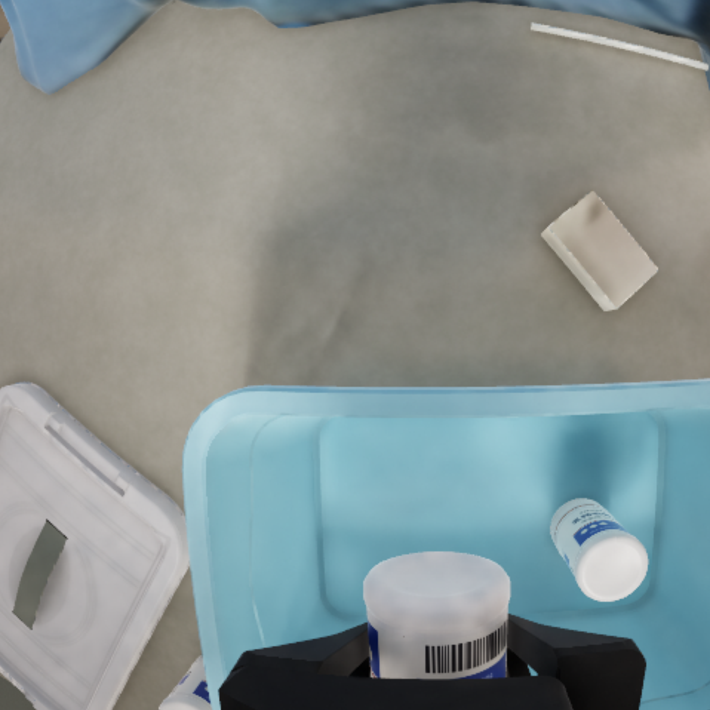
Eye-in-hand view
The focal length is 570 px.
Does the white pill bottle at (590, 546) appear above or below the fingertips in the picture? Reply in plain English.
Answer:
In the picture, the white pill bottle at (590, 546) is above the fingertips.
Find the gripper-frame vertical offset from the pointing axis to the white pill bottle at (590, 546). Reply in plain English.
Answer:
The gripper should go 1.9 cm down.
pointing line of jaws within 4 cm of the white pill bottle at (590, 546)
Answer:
no
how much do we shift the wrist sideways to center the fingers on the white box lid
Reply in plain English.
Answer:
My estimate is 33.4 cm to the left.
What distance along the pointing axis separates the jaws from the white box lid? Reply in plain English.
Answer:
About 21.0 cm, forward only.
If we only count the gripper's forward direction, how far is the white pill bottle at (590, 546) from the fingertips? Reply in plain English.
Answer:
It's 12.9 cm.
